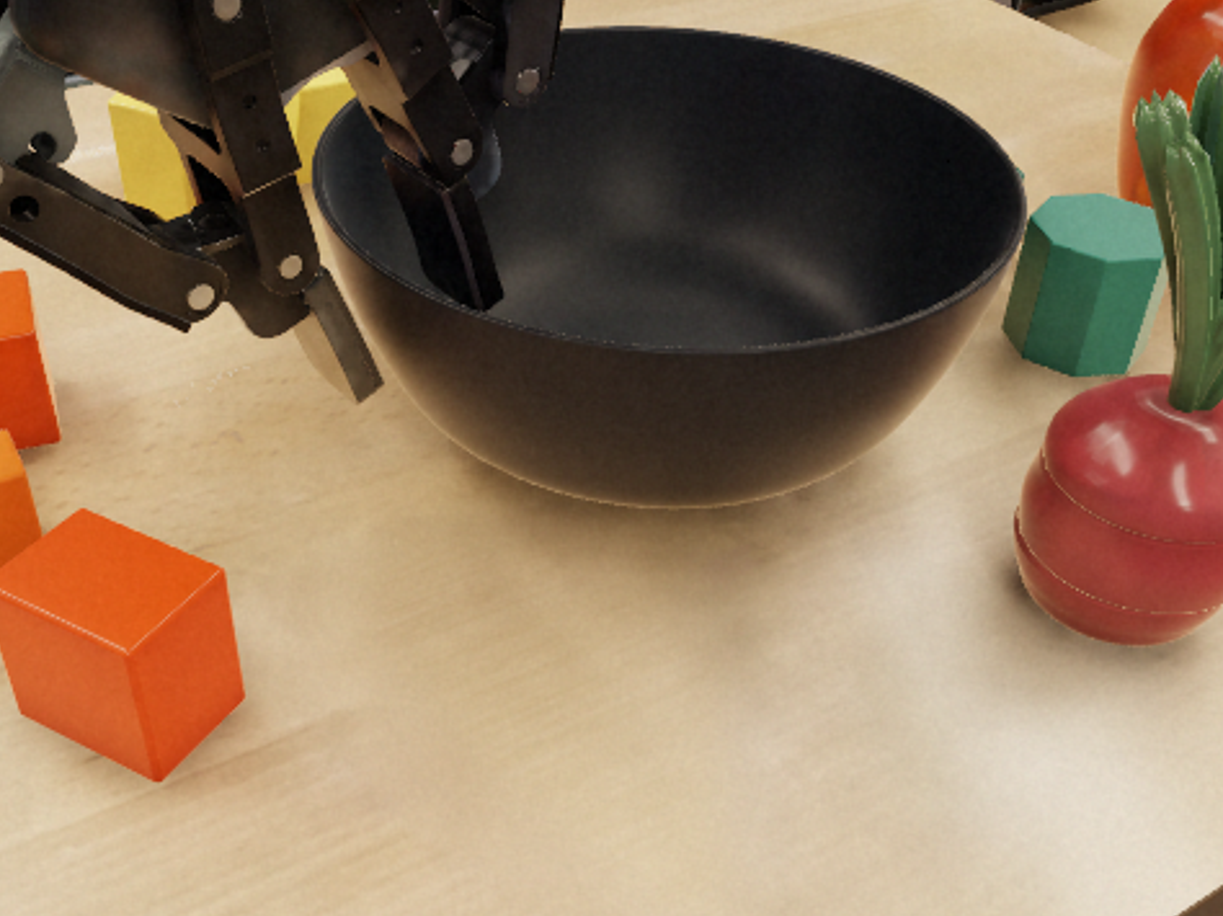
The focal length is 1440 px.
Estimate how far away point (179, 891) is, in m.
0.26
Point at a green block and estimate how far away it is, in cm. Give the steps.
Position in the image: (1074, 248)
Edges: (1066, 374), (1111, 196)
Span in pixels = sqrt((1111 - 1066)**2 + (374 - 196)**2) = 184 px
Actual span ~ 5.2 cm
Distance = focal length * actual span / span in pixels = 1440 * 5.2 / 184 = 40.7 cm
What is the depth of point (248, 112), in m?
0.25
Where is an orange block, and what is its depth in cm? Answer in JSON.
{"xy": [156, 612], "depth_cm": 26.3}
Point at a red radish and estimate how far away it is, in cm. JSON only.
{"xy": [1139, 455], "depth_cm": 28.7}
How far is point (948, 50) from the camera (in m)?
0.58
